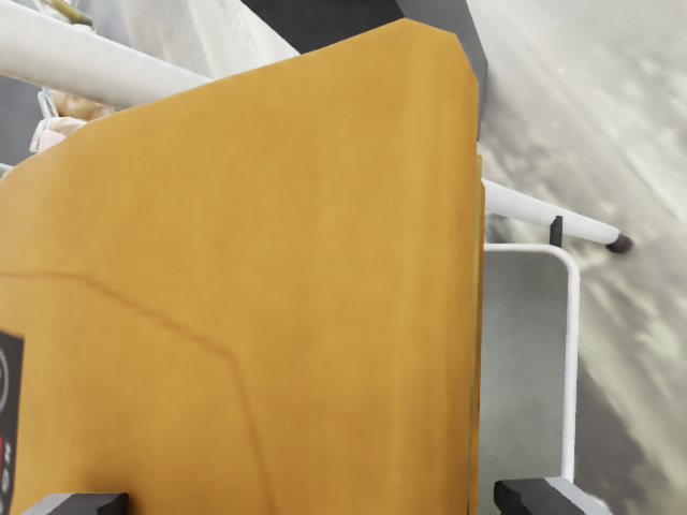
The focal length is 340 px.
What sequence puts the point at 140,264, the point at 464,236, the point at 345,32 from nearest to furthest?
1. the point at 464,236
2. the point at 140,264
3. the point at 345,32

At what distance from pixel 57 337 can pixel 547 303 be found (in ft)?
1.195

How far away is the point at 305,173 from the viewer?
0.186ft

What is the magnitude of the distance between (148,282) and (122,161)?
31 mm

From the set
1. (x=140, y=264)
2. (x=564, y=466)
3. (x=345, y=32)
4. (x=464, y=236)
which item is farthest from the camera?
(x=345, y=32)

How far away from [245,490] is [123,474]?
0.035 m

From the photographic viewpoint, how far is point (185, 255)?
2.65 inches

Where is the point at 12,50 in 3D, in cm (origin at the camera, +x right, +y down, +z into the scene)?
(-11.7, -7.3, 11.9)

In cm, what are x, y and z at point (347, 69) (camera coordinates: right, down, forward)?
(0.1, -3.1, 5.6)

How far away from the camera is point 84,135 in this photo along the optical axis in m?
0.087

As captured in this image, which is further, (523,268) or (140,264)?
(523,268)

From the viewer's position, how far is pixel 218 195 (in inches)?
2.56

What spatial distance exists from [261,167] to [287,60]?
0.021m

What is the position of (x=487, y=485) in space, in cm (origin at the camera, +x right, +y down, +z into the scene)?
(14.6, 23.0, 34.1)

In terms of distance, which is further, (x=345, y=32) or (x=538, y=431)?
(x=345, y=32)

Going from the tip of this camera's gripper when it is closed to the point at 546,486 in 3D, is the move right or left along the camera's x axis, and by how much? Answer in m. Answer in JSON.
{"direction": "right", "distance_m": 0.048}

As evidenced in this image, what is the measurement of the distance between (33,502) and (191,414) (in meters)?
0.069

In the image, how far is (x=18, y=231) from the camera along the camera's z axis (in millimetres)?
105

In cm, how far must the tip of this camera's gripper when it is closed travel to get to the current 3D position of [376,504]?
3.8

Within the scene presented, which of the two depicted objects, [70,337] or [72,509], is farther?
[70,337]

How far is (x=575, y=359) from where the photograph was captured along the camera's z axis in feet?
1.025

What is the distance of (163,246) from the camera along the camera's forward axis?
2.77 inches

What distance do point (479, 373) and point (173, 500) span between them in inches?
3.12

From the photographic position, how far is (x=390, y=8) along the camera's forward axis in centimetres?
32.1

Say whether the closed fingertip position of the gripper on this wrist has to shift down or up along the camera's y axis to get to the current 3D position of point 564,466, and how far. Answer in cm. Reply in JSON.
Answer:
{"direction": "down", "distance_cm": 13.4}

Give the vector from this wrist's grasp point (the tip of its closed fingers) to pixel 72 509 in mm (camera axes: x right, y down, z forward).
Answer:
(-45, -10, -11)

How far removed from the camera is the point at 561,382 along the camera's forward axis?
12.38 inches
